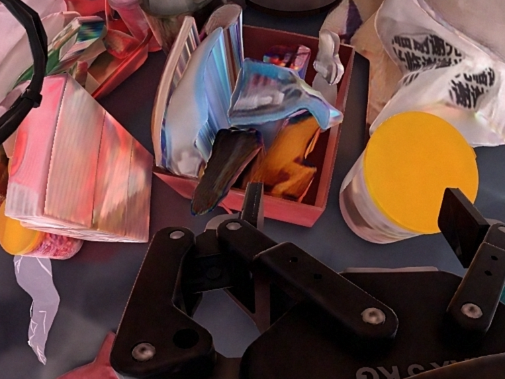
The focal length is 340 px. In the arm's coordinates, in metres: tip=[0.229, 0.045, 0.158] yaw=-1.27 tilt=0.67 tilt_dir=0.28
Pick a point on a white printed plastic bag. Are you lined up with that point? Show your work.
White printed plastic bag: pixel (472, 78)
Going straight down, the gripper lands at: (311, 234)
Offset right in the picture ≈ 0.153 m
Offset up in the picture ≈ 0.147 m
Picture right, in the arm's axes = (cos(yaw), sin(yaw)) = (cos(-1.27), sin(-1.27)) = (0.296, -0.955)
Picture up, in the arm's axes = (-sin(yaw), cos(yaw)) = (0.955, 0.296)
Move = offset right × picture right + offset up × picture up = 0.153 × (0.296, -0.955) + 0.147 × (0.955, 0.296) = (0.186, -0.103) m
New position = tip + move = (0.229, 0.045) + (0.186, -0.103) = (0.415, -0.058) m
Distance to move = √(0.186² + (-0.103)²) = 0.213 m
Lined up (within 0.02 m)? 0.213 ≥ 0.02, so no
